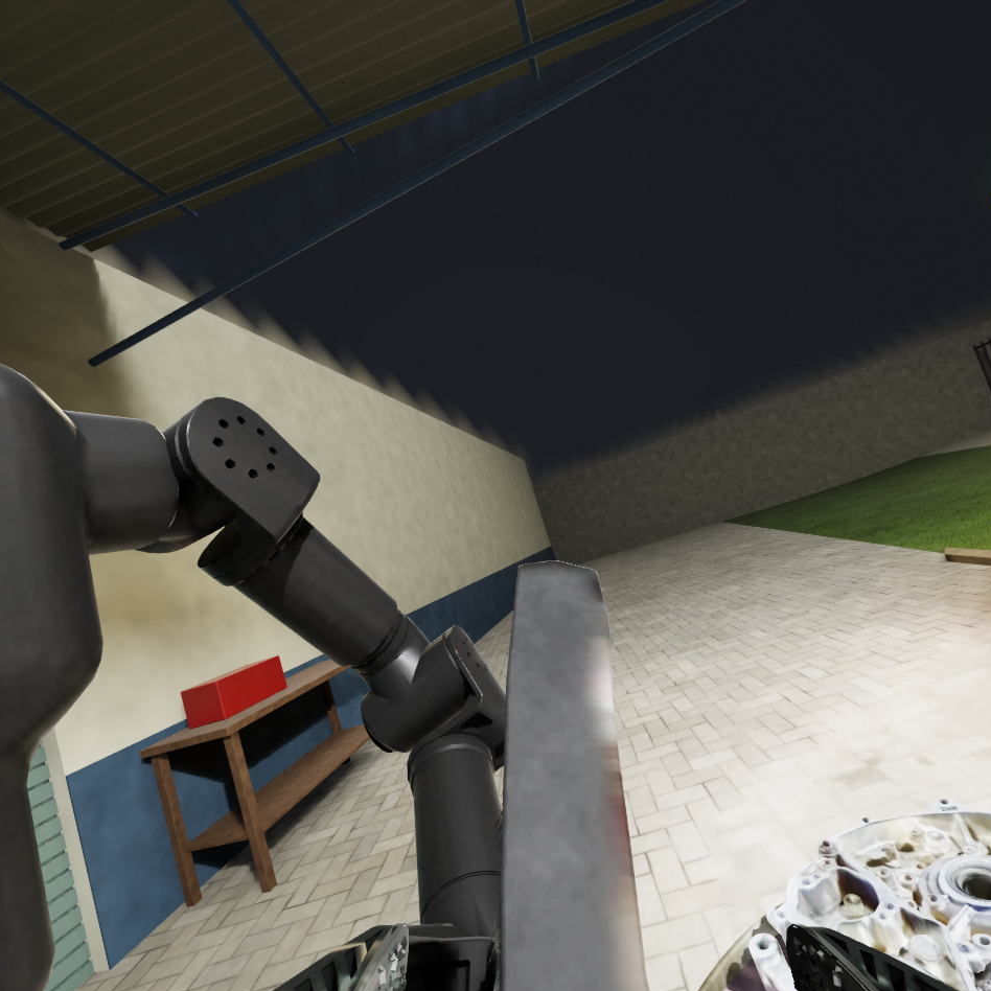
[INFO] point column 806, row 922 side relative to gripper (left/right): right
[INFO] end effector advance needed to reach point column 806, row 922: 0.28 meters
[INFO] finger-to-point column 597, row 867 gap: 0.02 meters
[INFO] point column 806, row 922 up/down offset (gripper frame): 0.25 meters down
